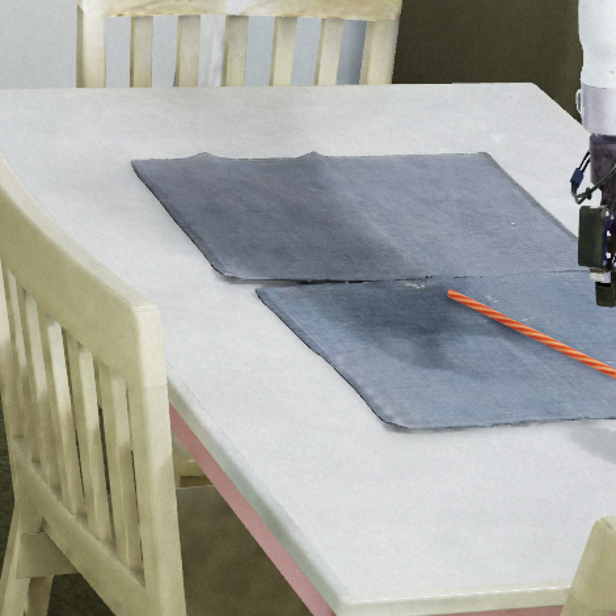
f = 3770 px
I want to know how far the spot at pixel (534, 198) is from the camera. Measure in feet. A rough figure will do. Number only. -> 14
I want to know how far the red straw at (469, 300) is from the camera. Measure in feet. A rough figure will do. Number only. -> 13
I want to know how far the placemat at (365, 228) is from the camera. Measure in feet. A rough figure will do. Number only. -> 13
I want to know how far the spot at pixel (206, 408) is from the camera. Measure in feet. A rough figure will do. Number only. -> 12
